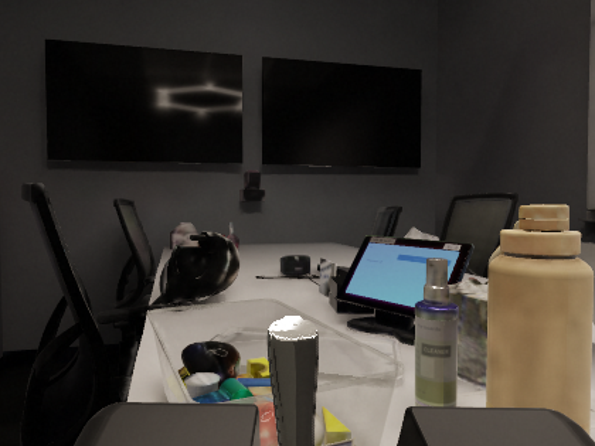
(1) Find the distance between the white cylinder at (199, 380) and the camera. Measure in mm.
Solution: 521
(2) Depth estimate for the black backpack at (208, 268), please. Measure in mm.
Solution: 1126
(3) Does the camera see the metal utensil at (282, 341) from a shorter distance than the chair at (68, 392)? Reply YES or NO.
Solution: YES.
